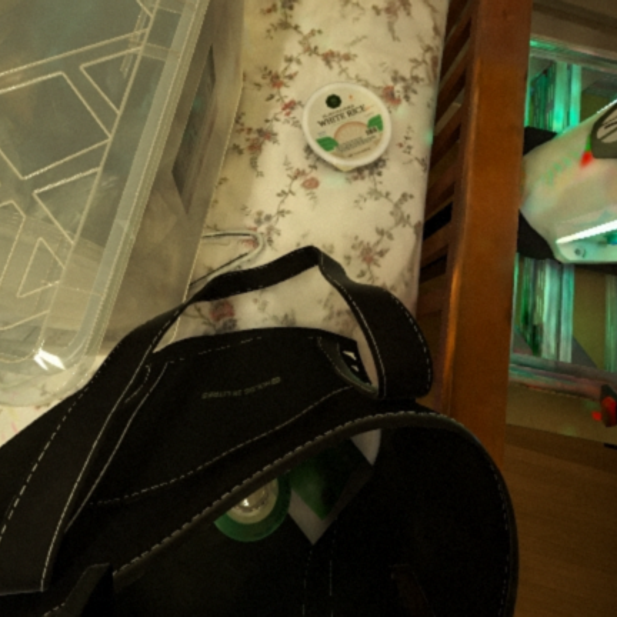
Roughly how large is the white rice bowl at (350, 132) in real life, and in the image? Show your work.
Physical size ≈ 13.6 cm
Edges: (314, 92), (378, 156)
Size in pixels = √((378 - 314)² + (156 - 92)²) = 91 px
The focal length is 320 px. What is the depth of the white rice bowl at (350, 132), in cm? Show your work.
Depth = focal length × physical size / size in pixels = 320 × 13.6 / 91 = 47.8 cm
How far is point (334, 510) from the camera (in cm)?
33.1
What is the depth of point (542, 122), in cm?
47.2
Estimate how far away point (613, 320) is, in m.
0.43
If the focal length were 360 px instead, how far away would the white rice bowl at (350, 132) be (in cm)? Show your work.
Depth = focal length × physical size / size in pixels = 360 × 13.6 / 91 = 53.8 cm
